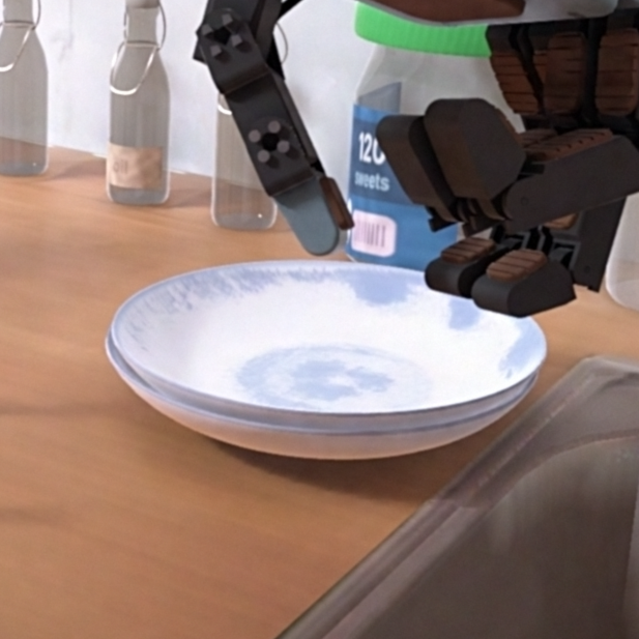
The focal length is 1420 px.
distance from camera to the swing top bottle at 135,171? Roughly is fine.
Answer:
40 inches
Not the pixel distance, the real one: how far is the swing top bottle at 135,171 from the blue patterned dish at 418,435? Roughly is fine.
Answer:
18 inches
What depth does the camera see the spot at 453,112 at? Roughly is fine.
Answer:
15 inches
